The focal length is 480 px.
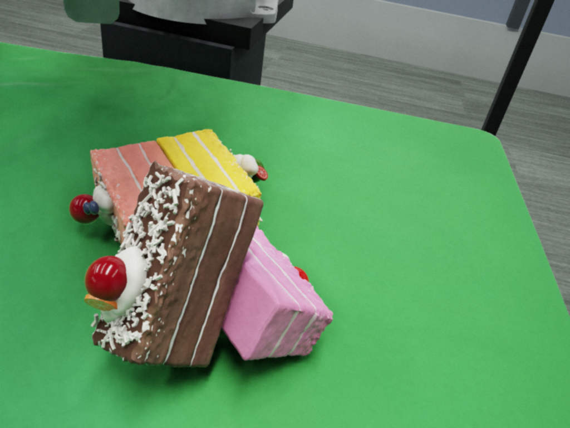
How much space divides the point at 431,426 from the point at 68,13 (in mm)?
191

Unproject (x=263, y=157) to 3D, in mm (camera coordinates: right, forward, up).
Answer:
(-14, 307, 36)

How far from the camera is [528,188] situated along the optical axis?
5.897ft

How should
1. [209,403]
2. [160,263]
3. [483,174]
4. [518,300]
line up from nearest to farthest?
[160,263] → [209,403] → [518,300] → [483,174]

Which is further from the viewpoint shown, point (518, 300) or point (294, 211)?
point (294, 211)

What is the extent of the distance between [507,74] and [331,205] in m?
0.827

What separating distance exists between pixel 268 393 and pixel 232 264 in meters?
0.050

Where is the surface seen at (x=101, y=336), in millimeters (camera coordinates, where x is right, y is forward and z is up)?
(-59, 154, -39)

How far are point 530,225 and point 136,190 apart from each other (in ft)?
0.737

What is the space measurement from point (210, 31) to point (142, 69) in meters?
0.114

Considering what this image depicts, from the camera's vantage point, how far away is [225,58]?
480 mm

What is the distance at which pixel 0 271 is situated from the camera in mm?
201

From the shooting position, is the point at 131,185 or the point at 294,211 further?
the point at 294,211

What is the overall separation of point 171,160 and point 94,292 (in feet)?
0.366

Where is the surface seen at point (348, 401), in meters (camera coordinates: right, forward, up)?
(0.023, 0.175, -0.068)

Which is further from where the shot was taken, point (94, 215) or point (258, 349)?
point (94, 215)

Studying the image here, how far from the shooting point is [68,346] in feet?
0.581

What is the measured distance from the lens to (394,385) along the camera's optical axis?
18.3 centimetres

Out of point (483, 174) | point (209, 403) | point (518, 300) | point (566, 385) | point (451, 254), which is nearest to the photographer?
point (209, 403)

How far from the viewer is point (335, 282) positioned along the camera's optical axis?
0.733 feet

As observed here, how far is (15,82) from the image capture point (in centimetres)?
34.6

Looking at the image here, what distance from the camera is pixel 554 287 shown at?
24.3 cm

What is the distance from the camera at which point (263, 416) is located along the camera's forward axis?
6.53 inches
